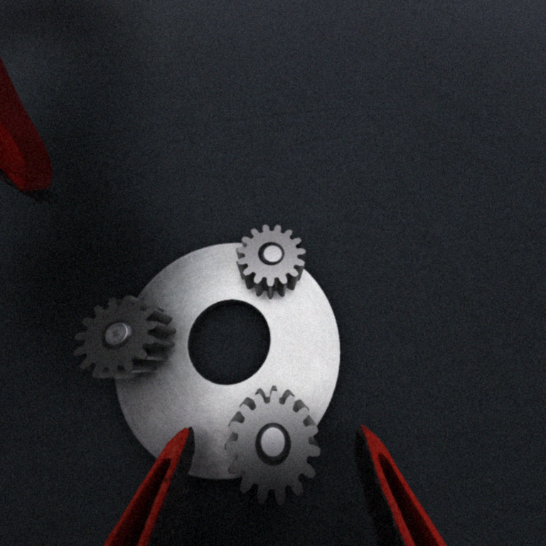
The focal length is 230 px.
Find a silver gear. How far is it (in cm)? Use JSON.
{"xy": [291, 470], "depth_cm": 9.7}
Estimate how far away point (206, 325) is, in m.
0.15
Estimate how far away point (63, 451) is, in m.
0.13
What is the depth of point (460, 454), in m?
0.13
